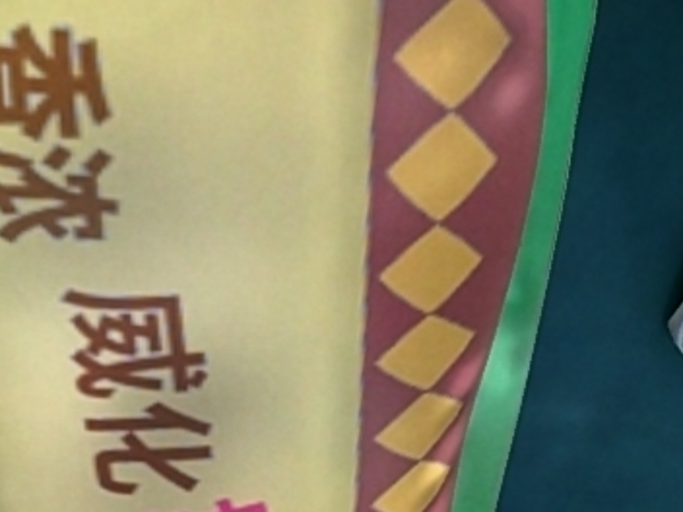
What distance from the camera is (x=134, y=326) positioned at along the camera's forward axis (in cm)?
11.2

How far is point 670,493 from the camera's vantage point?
0.744ft

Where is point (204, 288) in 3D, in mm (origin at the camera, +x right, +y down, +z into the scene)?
(-13, 3, 110)

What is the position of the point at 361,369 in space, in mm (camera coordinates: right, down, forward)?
(2, 12, 119)

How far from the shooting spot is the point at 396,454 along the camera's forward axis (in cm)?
12.7

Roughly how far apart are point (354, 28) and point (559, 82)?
0.080 ft

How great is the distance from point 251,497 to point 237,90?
49 mm

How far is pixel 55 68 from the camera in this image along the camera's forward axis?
97 millimetres

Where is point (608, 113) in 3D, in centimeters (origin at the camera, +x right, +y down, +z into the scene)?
(4.1, -2.2, 18.2)

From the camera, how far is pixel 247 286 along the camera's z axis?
0.111m

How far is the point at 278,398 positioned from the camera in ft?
0.392

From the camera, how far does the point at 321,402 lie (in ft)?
0.395

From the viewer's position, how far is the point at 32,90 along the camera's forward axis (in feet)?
0.319

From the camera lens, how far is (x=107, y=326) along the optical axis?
0.367 feet
